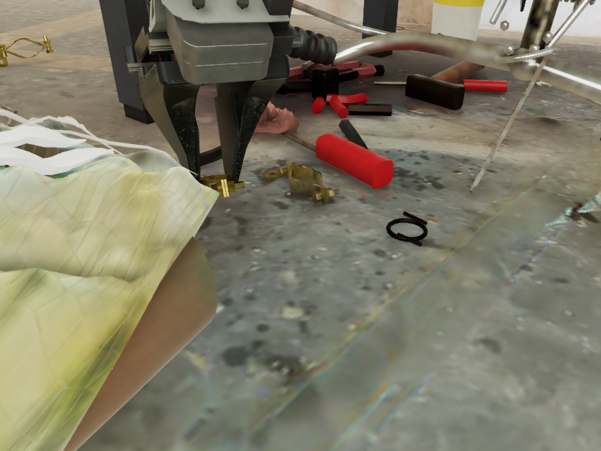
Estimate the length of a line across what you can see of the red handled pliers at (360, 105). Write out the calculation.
Real span ≈ 7.1 cm
Edges: (331, 106), (391, 104)
Span in pixels = √((391 - 331)² + (106 - 104)²) = 60 px
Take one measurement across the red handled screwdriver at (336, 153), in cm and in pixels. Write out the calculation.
Real span ≈ 2.7 cm
Edges: (330, 165), (344, 139)
Span in pixels = √((344 - 330)² + (165 - 139)²) = 30 px
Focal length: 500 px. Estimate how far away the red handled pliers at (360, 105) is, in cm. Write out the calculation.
Distance from the camera = focal length · real span / span in pixels = 500 · 7.1 / 60 = 59.2 cm
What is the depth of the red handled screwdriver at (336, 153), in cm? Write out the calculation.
Distance from the camera = focal length · real span / span in pixels = 500 · 2.7 / 30 = 45.0 cm
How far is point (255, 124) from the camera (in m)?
0.341
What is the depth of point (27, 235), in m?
0.152
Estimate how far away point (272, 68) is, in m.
0.292
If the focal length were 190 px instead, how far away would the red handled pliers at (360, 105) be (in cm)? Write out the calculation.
Distance from the camera = focal length · real span / span in pixels = 190 · 7.1 / 60 = 22.5 cm
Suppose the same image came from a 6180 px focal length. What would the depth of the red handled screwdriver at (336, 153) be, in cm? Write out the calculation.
Distance from the camera = focal length · real span / span in pixels = 6180 · 2.7 / 30 = 556.2 cm
